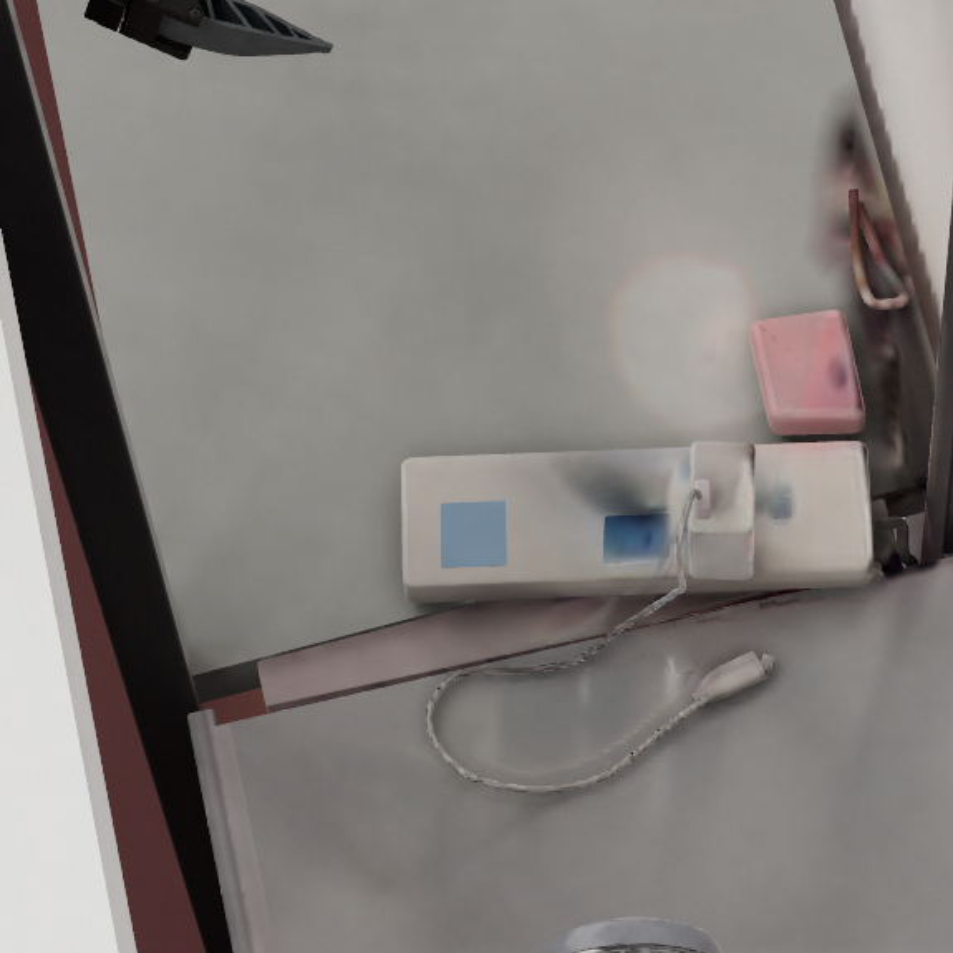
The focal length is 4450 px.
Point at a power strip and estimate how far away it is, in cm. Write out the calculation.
Location: (564, 517)
Edges: (544, 452), (550, 598)
Size in the image = √((550 − 544)² + (598 − 452)²) = 146 px
Actual size ≈ 6.8 cm
Depth = focal length × actual size ÷ size in the image = 4450 × 6.8 ÷ 146 = 207.3 cm
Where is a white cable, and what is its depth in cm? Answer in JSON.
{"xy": [748, 665], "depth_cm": 203.1}
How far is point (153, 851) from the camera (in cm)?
280.1
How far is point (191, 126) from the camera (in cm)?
217.2
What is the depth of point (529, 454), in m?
2.06
